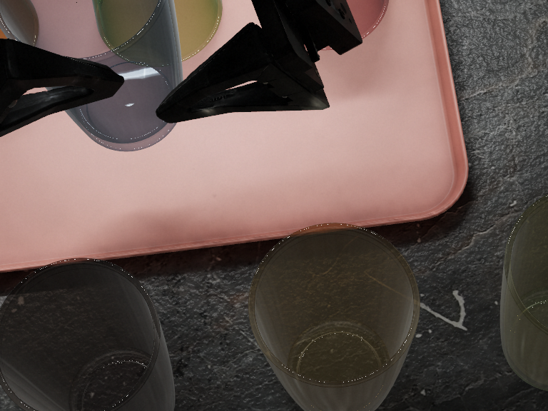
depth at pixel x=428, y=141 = 80.8 cm.
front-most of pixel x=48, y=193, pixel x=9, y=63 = Pixel x=9, y=63.
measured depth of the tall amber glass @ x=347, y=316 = 75.6 cm.
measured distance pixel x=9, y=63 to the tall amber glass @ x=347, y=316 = 29.6 cm.
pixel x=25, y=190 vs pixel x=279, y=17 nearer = Pixel x=279, y=17.
